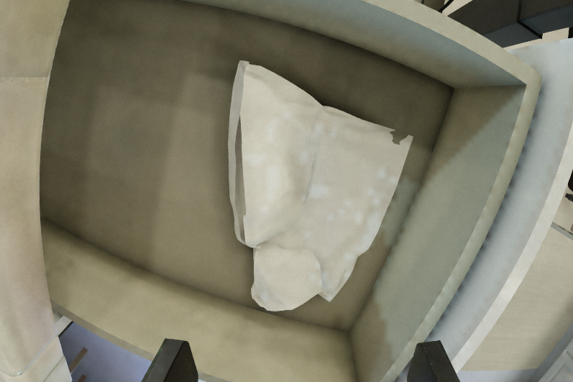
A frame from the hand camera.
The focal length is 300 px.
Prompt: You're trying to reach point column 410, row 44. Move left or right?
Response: Right, no doubt.

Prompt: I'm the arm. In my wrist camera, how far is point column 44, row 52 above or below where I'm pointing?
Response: Just 11.0 cm up.

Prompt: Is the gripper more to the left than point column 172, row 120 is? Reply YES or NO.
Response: NO.

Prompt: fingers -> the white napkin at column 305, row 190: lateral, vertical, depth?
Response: Head 0.3 cm right, 1.3 cm up and 15.5 cm forward.

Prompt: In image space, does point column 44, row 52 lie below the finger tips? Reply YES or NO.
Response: NO.

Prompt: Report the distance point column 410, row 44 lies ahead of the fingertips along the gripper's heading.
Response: Looks like 10.2 cm.

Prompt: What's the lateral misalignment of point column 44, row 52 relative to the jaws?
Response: Approximately 10.8 cm left.

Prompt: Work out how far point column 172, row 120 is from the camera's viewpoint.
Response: Approximately 22.7 cm.

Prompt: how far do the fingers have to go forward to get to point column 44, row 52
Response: Still 2.2 cm.

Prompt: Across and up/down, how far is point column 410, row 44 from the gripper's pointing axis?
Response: The in-plane displacement from the gripper axis to point column 410, row 44 amounts to 6.6 cm right and 11.9 cm up.

